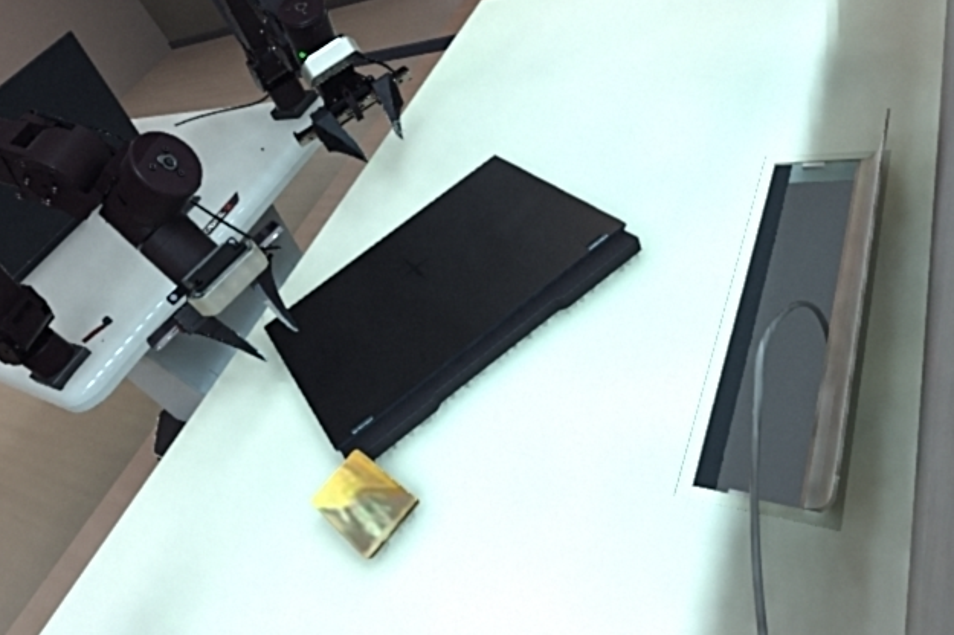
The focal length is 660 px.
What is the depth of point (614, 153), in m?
0.774
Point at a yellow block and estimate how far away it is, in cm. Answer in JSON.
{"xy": [360, 509], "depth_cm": 55.7}
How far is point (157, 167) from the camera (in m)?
0.557
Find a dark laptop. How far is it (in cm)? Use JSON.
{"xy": [501, 220], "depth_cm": 73.4}
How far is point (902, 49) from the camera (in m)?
0.692
